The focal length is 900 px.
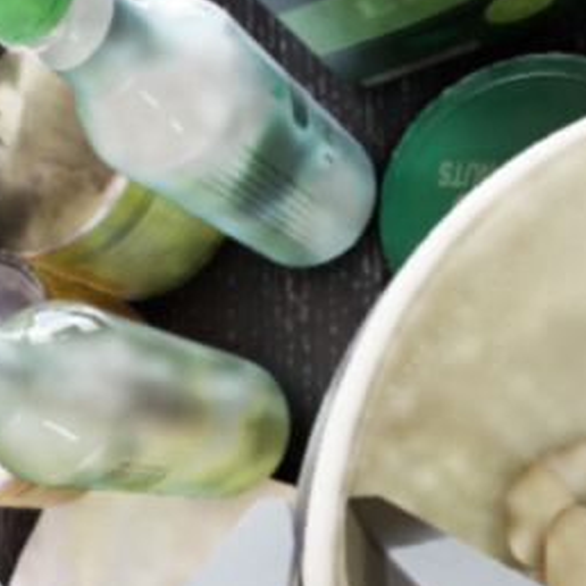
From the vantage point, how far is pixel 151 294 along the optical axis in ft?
1.094

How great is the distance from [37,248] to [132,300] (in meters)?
0.059

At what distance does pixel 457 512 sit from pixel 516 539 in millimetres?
11

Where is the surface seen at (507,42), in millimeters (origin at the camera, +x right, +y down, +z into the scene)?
(66, -78, 299)

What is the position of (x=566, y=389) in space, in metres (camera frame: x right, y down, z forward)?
(0.043, 0.015, 0.146)

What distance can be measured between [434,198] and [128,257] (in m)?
0.101

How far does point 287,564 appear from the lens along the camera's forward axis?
8.4cm

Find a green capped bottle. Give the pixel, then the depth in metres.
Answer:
(96,419), 0.209 metres

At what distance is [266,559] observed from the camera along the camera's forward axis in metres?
0.085

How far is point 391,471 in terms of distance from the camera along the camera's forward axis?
5.01 inches

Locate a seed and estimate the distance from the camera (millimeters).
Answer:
[546,496], 145 millimeters

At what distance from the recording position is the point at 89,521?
307 millimetres

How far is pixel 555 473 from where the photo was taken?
14.7 centimetres

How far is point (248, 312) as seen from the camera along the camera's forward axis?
31.7 centimetres

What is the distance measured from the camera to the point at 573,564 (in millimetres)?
141
